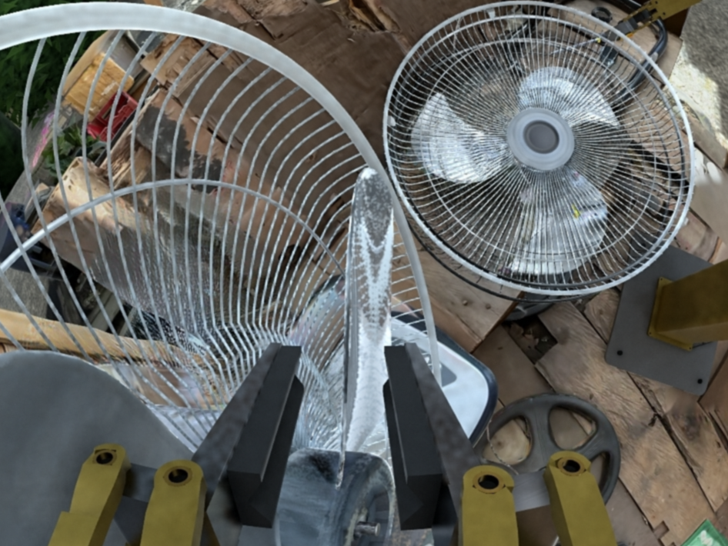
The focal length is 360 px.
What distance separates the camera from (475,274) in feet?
1.89

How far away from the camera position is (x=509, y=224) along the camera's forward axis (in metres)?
0.57

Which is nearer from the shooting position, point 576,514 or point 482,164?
point 576,514

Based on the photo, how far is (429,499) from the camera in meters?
0.07

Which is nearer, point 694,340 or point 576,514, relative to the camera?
point 576,514

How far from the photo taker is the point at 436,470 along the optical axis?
6.7cm

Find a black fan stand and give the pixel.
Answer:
(541, 444)

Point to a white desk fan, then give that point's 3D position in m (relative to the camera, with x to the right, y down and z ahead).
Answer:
[453, 377], at (0.132, 0.154, 0.504)

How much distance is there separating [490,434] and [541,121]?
87.3 cm

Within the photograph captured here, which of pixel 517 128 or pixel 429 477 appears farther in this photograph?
pixel 517 128

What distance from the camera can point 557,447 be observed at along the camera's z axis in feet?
2.88

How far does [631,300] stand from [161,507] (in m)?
1.23

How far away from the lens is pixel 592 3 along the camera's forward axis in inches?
24.31

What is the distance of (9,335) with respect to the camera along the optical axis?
73 mm

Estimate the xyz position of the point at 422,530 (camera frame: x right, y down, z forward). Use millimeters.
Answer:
(52, 226, 259)

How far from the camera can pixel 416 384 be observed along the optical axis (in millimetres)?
103

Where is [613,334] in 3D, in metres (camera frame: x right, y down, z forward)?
(0.766, 0.189, 0.914)

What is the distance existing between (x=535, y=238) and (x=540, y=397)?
0.68 metres

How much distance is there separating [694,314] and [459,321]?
0.70 m
